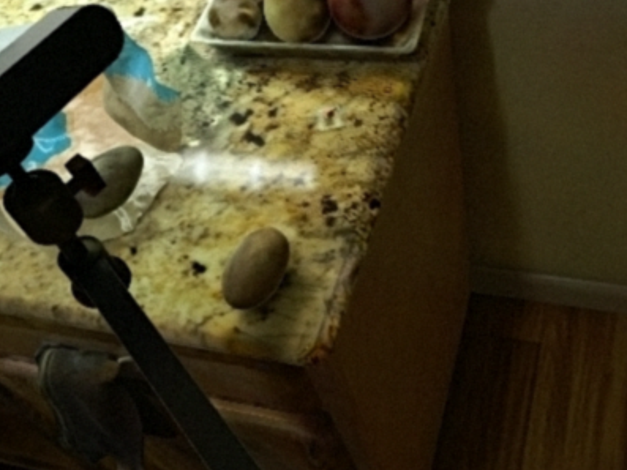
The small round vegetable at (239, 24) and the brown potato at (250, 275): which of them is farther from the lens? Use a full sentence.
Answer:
Of the small round vegetable at (239, 24) and the brown potato at (250, 275), the one with the larger depth is the small round vegetable.
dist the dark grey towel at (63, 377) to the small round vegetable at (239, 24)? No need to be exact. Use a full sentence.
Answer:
The Euclidean distance from the dark grey towel at (63, 377) to the small round vegetable at (239, 24) measures 0.44 meters.
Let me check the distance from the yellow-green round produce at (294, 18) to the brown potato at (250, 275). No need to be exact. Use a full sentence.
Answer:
Taking depth into account, the yellow-green round produce at (294, 18) and the brown potato at (250, 275) are 0.33 meters apart.
